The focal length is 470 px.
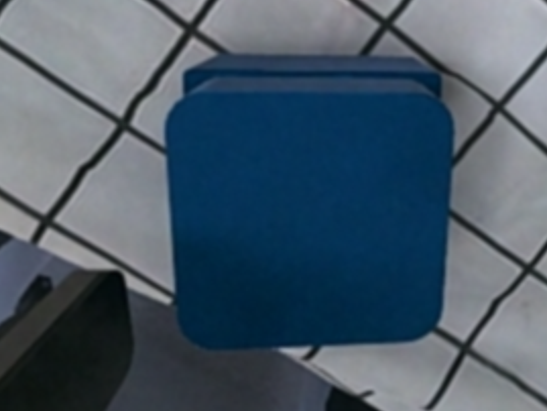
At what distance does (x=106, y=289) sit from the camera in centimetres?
9.2

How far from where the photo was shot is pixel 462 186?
0.157 m

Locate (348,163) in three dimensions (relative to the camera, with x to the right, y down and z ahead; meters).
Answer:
(0.017, -0.009, 0.099)

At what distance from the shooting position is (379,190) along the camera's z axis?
0.101 m

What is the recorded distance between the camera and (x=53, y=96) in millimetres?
161

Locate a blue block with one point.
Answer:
(316,159)

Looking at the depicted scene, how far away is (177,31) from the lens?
0.147m

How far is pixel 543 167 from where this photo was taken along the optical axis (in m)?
0.150

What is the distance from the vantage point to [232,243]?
0.110 m

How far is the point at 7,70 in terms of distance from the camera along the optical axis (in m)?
0.159

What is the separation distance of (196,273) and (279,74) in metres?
0.048

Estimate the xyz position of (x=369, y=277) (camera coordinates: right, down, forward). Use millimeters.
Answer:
(23, 15, 110)
